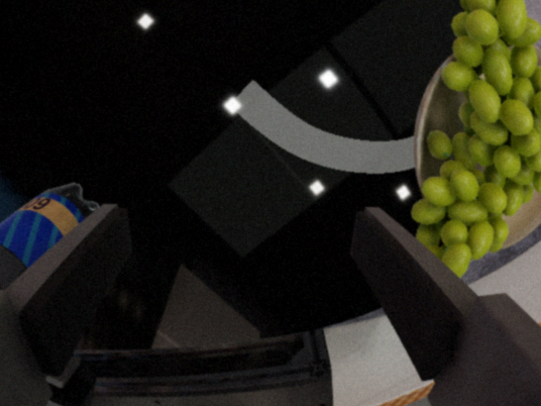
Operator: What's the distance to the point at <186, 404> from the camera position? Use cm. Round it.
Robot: The depth is 39 centimetres.
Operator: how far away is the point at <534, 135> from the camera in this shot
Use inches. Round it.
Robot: Around 6 inches.
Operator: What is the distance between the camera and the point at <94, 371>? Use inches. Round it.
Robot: Looks like 21 inches.
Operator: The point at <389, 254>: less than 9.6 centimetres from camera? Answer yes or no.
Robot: yes
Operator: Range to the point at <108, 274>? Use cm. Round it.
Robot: 6 centimetres.
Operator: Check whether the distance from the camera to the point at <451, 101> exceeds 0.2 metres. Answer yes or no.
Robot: yes
